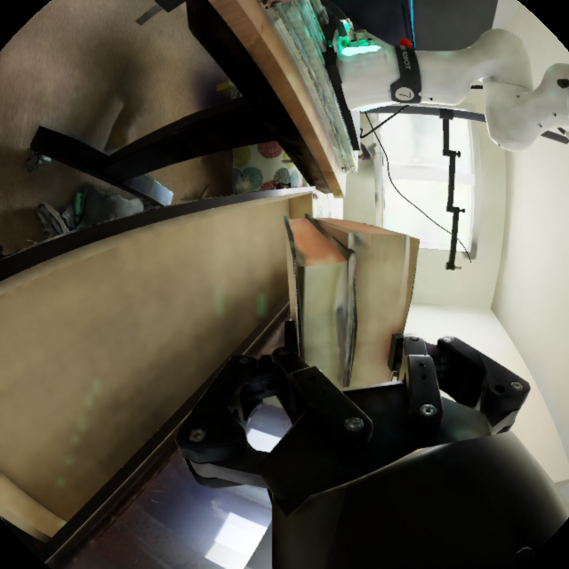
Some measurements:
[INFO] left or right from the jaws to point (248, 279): Left
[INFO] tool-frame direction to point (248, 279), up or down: Down
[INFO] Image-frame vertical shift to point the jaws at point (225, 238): Up
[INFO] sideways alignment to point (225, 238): Left by 0.134 m
